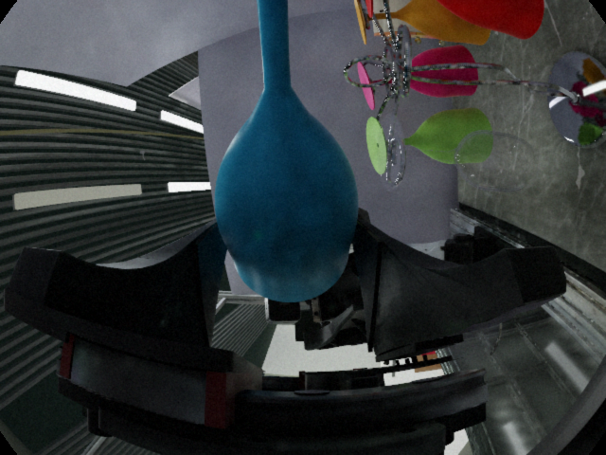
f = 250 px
Of the blue wine glass near (300, 226) and the silver wine glass rack near (568, 126), the lower depth value goes to the blue wine glass.
The clear wine glass near (500, 152) sits 17.8 cm from the camera.
From the viewpoint of this photo, the spot at pixel (190, 305) is 10.0 cm away.
